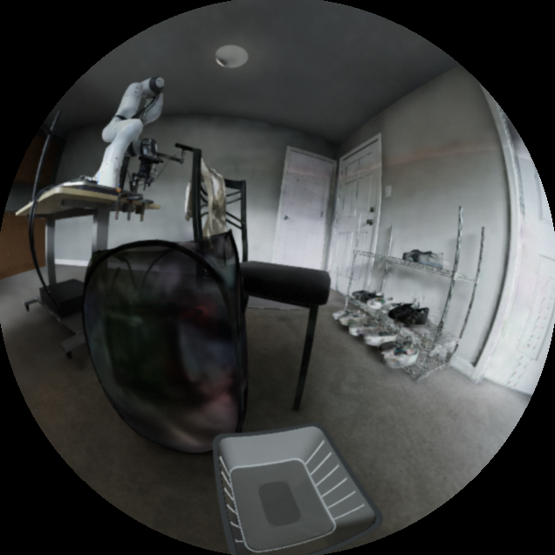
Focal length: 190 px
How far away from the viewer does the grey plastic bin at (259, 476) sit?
12.8 inches
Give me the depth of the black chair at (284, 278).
23.2 inches
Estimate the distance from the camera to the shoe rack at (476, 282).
27.6 inches
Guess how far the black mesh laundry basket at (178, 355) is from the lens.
10.5 inches
